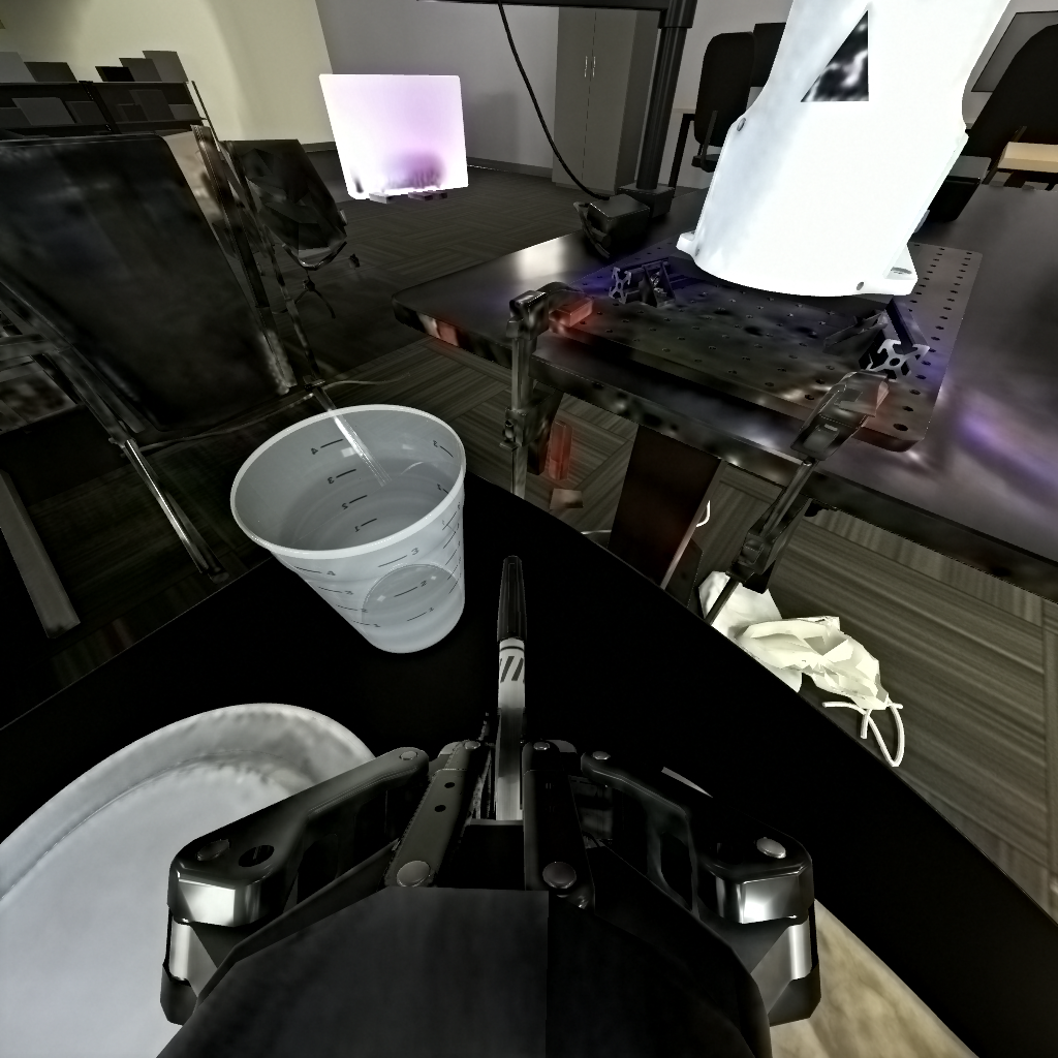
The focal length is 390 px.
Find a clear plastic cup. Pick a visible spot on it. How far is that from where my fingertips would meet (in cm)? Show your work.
Where the fingertips would meet: pixel (511, 732), depth ~ 16.7 cm
Clear plastic cup: pixel (405, 596), depth ~ 17.5 cm
Forward = object depth - fingertip depth = 17.5 - 16.7 = 0.8 cm
Right of the fingertips ~ -4.8 cm
Down from the fingertips ~ -5.6 cm
Distance = sqrt(forward**2 + right**2 + down**2) = sqrt(0.8**2 + (-4.8)**2 + (-5.6)**2) = 7.4 cm
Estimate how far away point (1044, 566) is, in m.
0.18
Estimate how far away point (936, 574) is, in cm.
111.2
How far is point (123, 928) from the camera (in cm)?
14.5
